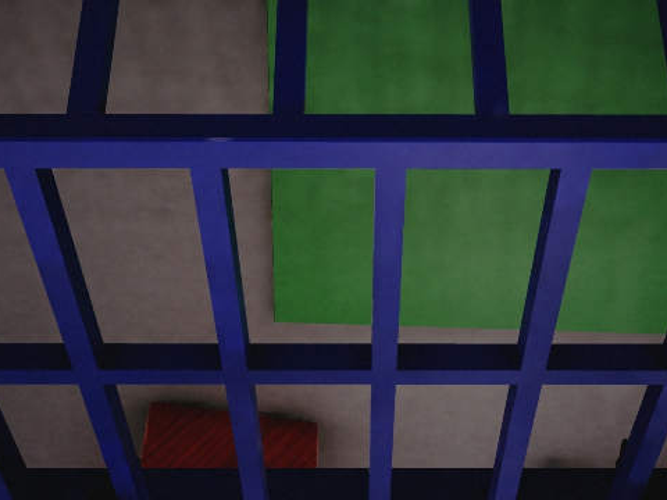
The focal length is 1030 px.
pixel column 600, row 465 rearward offset from the cage near column 409, row 145 - 304 millimetres.
pixel column 374, row 497 range from camera - 148 millimetres.
pixel column 437, row 320 depth (from camera) - 334 millimetres.
closest between pixel column 596, row 31 and pixel column 641, row 359 - Pixel column 641, row 359.
